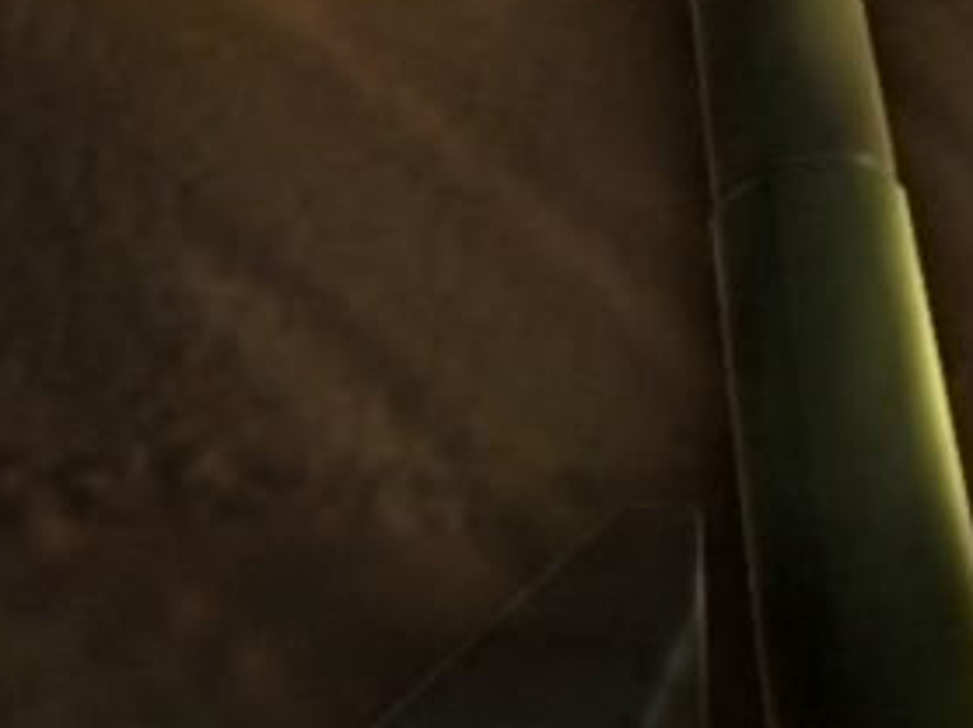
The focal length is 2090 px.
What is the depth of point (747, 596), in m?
0.123
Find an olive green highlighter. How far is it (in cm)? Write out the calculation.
Position in the image: (922, 670)
Edges: (746, 522), (965, 488)
Size in the image = √((965 − 746)² + (522 − 488)²) = 222 px
Physical size ≈ 1.2 cm
Distance from the camera = focal length × physical size ÷ size in the image = 2090 × 1.2 ÷ 222 = 11.3 cm
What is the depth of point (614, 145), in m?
0.133
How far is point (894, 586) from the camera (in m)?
0.109
